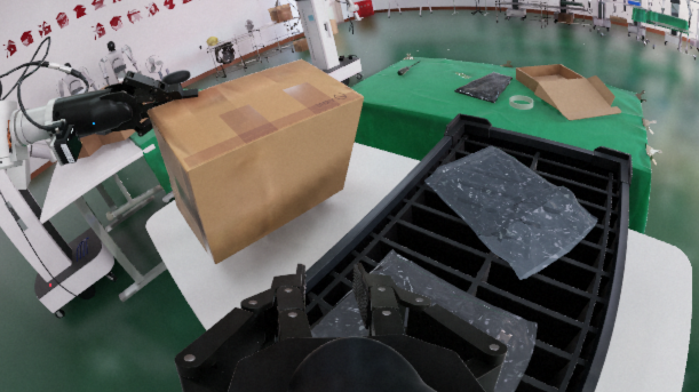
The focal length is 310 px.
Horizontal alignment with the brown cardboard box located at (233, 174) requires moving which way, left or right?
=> Left.
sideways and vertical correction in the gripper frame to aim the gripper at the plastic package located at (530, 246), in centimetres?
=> Right: 22.4 centimetres; down: 1.4 centimetres.
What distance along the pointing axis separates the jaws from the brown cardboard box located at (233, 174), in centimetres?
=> 21.1 centimetres.
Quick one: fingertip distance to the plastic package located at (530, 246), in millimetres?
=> 236 millimetres.
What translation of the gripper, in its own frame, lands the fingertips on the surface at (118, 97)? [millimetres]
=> Left: 305 millimetres; up: 173 millimetres; forward: 213 millimetres.
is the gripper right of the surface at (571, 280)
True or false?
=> False.
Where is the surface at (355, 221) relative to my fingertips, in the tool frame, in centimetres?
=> Right: 7.5 centimetres; down: 4.6 centimetres; forward: 40.7 centimetres.
